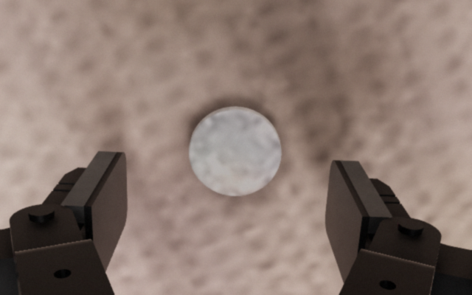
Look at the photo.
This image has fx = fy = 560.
Compute the depth of the pale round disc seen at column 242, row 163 in camera coordinates. Give it in centimeters.

I'd estimate 16.7 cm.

Does the pale round disc seen at column 242, row 163 stretch wider than 1.2 cm?

Yes.

